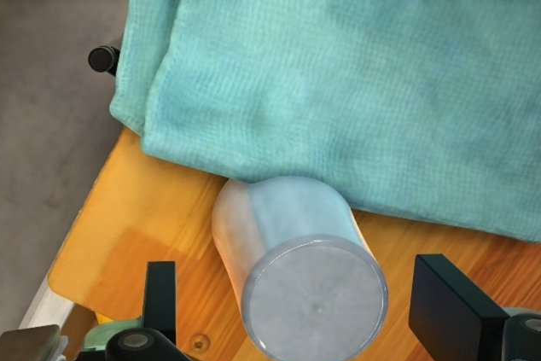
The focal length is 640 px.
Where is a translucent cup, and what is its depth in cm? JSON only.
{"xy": [276, 225], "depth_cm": 17.1}
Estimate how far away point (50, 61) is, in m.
0.761
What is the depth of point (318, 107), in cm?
20.5
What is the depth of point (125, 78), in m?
0.204
